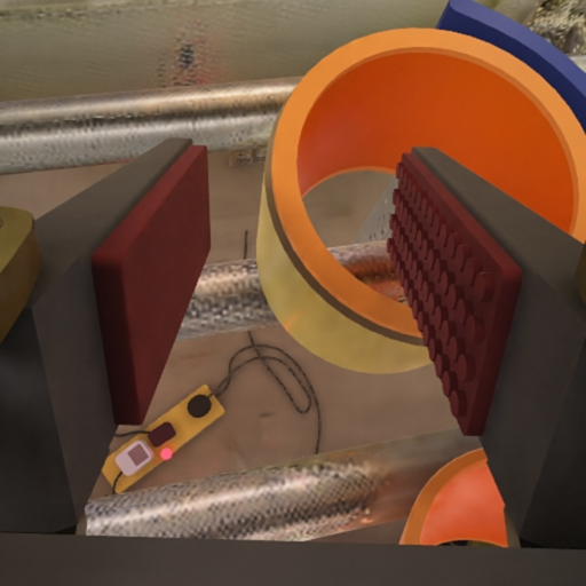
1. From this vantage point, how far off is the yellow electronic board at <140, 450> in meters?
0.756 m
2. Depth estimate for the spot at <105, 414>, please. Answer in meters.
0.057 m
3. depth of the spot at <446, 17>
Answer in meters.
0.140 m
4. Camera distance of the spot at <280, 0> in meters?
0.211 m
